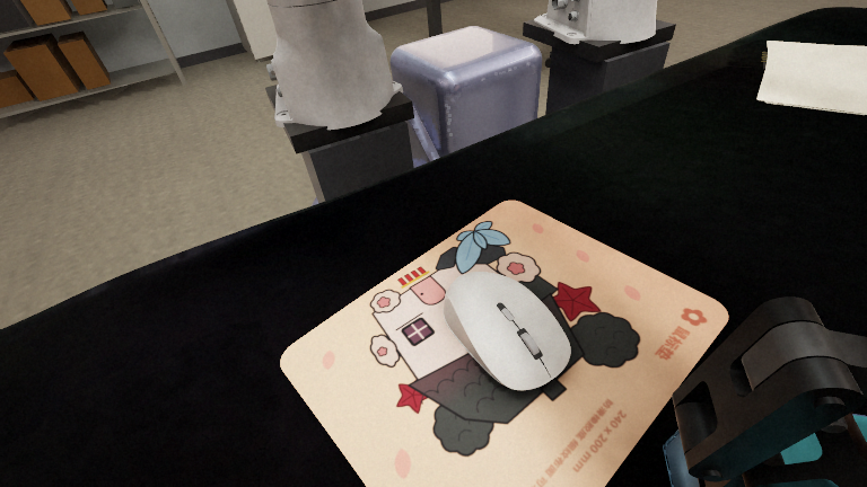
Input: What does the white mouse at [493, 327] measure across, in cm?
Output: about 6.1 cm
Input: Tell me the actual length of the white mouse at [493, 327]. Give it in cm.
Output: about 9.6 cm
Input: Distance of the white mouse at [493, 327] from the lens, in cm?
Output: about 26.6 cm
